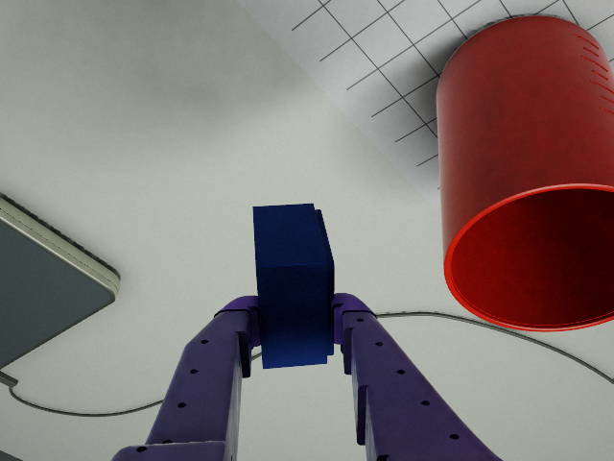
At what distance from the camera does the blue block seen at (x=306, y=315) appear?
a) 15.4 cm
b) 10.7 cm
a
I'd like to know which is nearer the camera: the point at (x=432, y=460) or the point at (x=607, y=228).
a) the point at (x=607, y=228)
b) the point at (x=432, y=460)
b
At what distance from the camera does the point at (x=411, y=414) appear?
a) 2.9 cm
b) 22.9 cm
c) 5.8 cm
d) 11.5 cm
d
